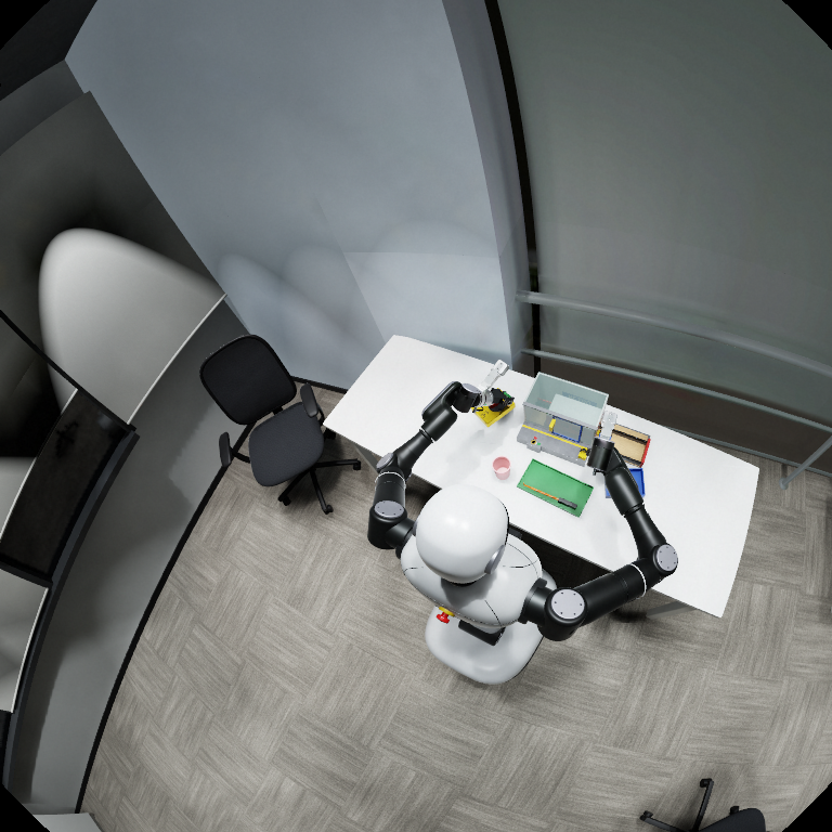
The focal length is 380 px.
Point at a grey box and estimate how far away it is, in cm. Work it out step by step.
Position in the image: (554, 403)
Opposite edges: (550, 454), (573, 382)
Apparent size = √((573 - 550)² + (454 - 382)²) = 76 px
True size ≈ 27.5 cm
Distance = focal length · true size / apparent size = 380 · 27.5 / 76 = 137.5 cm
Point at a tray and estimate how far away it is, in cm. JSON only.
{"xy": [546, 479], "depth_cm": 130.4}
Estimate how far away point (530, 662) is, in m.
1.554
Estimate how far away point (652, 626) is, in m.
1.456
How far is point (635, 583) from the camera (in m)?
0.680
